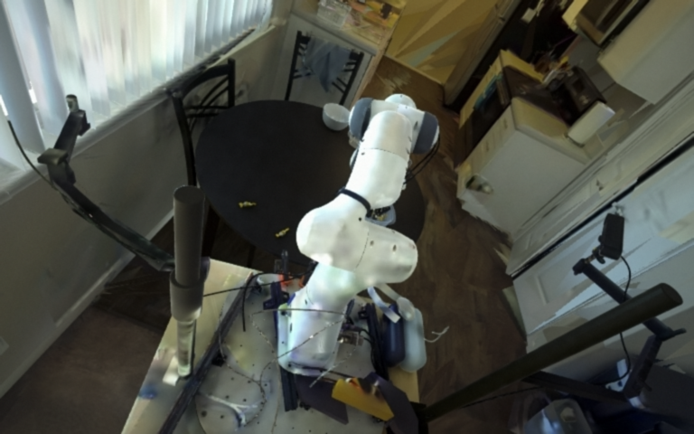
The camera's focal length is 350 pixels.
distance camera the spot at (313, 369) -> The spot at (313, 369) sits about 0.85 m away.
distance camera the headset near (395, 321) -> The headset near (395, 321) sits about 0.97 m away.
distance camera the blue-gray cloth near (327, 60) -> The blue-gray cloth near (327, 60) sits about 2.36 m away.
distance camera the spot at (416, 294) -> The spot at (416, 294) sits about 2.32 m away.
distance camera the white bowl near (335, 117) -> The white bowl near (335, 117) sits about 1.92 m away.
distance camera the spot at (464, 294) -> The spot at (464, 294) sits about 2.48 m away.
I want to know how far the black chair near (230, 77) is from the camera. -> Somewhere near 1.72 m.
